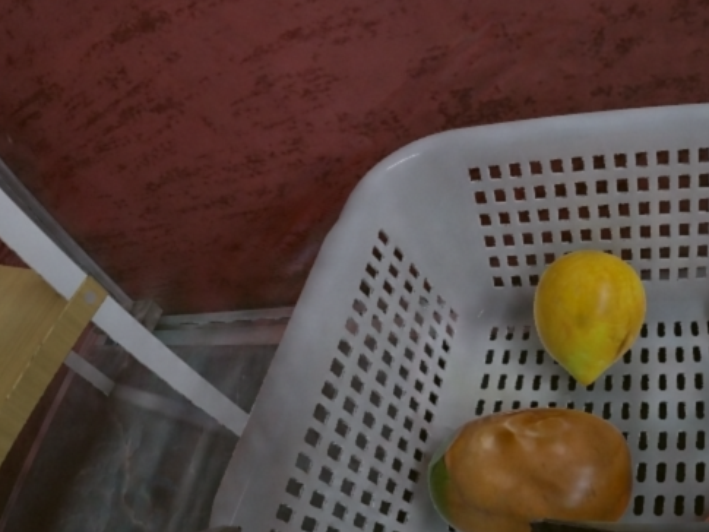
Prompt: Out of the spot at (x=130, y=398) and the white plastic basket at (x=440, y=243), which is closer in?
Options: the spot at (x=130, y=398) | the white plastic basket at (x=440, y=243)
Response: the white plastic basket at (x=440, y=243)

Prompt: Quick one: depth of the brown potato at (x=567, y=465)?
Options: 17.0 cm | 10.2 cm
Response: 17.0 cm

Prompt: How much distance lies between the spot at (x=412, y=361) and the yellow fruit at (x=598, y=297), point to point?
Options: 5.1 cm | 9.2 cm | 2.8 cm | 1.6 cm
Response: 9.2 cm

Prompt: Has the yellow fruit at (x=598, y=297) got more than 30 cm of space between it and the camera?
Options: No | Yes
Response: No

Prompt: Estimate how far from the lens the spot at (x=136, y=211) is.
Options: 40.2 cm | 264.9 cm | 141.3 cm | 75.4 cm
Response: 40.2 cm

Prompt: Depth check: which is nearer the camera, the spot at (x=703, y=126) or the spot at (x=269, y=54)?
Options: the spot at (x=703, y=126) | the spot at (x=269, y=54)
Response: the spot at (x=703, y=126)

